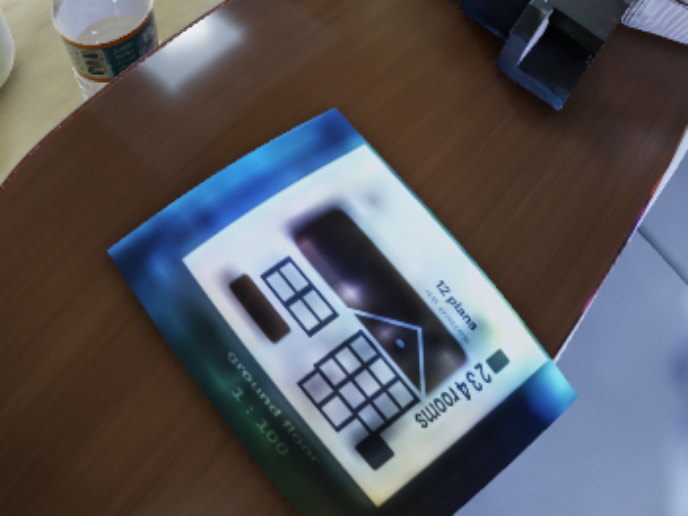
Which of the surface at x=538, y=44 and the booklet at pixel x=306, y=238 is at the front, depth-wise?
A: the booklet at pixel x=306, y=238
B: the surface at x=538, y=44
A: the booklet at pixel x=306, y=238
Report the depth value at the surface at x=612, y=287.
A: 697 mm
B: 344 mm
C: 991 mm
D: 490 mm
C: 991 mm
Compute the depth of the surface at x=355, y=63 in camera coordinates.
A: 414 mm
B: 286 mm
B: 286 mm
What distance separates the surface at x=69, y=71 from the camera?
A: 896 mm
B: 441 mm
B: 441 mm
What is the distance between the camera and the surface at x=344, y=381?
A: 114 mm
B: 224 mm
B: 224 mm
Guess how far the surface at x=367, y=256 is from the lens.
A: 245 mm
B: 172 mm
A: 245 mm
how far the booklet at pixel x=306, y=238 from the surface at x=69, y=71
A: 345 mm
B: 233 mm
A: 345 mm
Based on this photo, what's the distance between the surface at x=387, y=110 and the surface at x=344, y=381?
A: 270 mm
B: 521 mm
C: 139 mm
C: 139 mm
